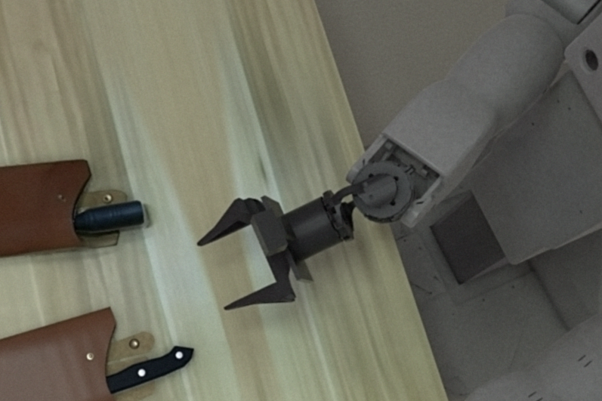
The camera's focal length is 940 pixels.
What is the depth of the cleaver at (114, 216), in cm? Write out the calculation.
Physical size ≈ 8.5 cm
Edge pixels: (74, 223), (144, 211)
Size in pixels = √((144 - 74)² + (223 - 211)²) = 71 px
Distance = focal length × physical size / size in pixels = 940 × 8.5 / 71 = 112.5 cm
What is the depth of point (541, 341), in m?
1.723
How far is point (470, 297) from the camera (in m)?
1.730
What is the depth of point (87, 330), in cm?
111.4
